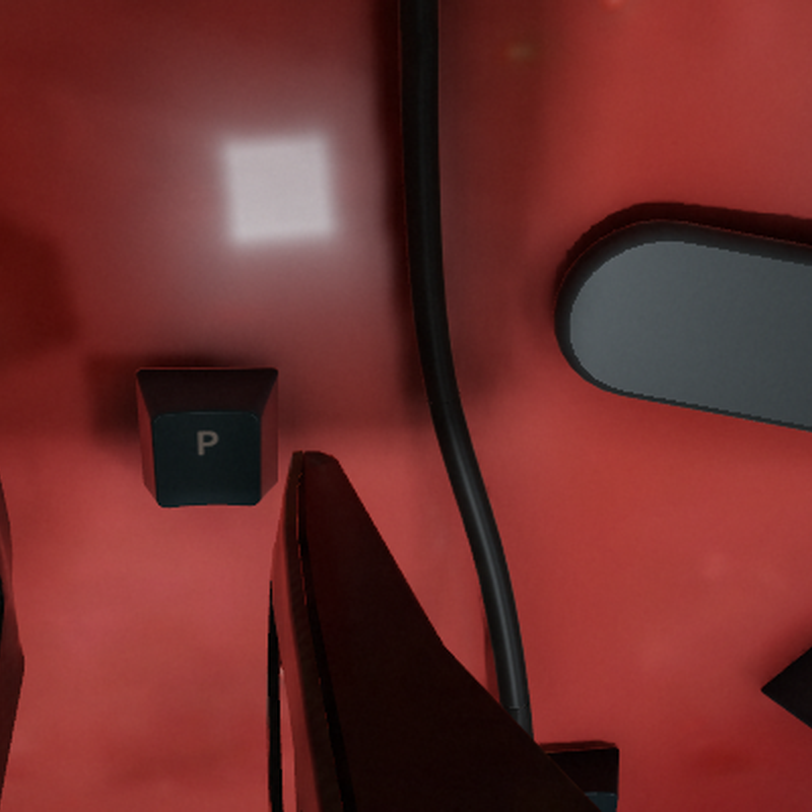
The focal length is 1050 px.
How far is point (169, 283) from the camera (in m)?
0.13
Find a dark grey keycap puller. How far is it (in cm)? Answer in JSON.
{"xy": [754, 317], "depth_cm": 12.2}
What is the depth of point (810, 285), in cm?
12.0
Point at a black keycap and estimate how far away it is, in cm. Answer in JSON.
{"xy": [197, 423], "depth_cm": 12.5}
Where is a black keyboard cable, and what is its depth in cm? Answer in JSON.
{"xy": [516, 701], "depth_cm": 14.4}
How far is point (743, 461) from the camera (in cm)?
14.2
